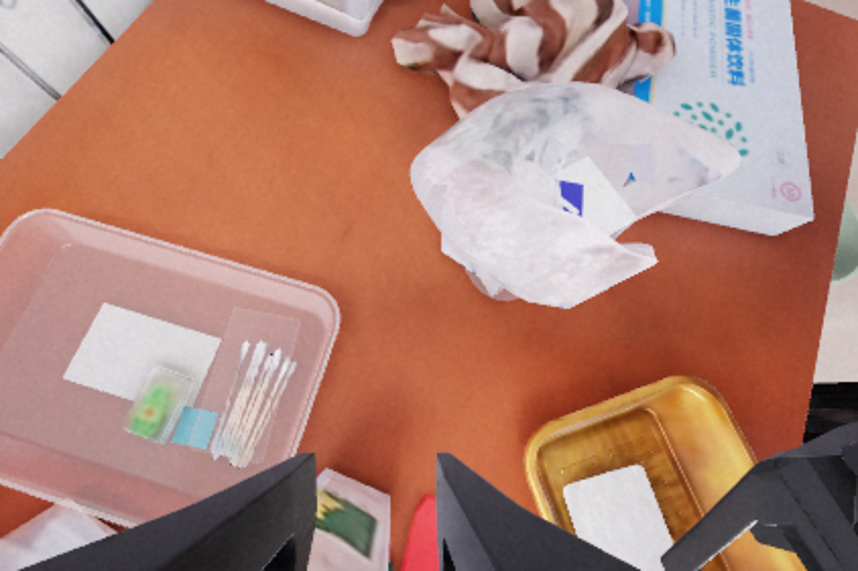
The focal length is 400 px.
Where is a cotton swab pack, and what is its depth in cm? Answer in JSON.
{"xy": [236, 435], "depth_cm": 27.4}
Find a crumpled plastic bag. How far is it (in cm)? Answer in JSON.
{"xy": [535, 246], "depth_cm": 23.6}
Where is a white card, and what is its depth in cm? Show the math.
Position in the image: (120, 334)
Opposite edges: (83, 340), (205, 378)
Size in pixels = √((205 - 83)² + (378 - 340)²) = 128 px
Actual size ≈ 9.6 cm
Depth = focal length × actual size / size in pixels = 400 × 9.6 / 128 = 30.0 cm
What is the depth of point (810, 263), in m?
0.343
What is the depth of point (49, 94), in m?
0.421
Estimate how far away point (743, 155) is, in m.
0.331
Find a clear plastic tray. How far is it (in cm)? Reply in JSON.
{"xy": [35, 279], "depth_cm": 30.9}
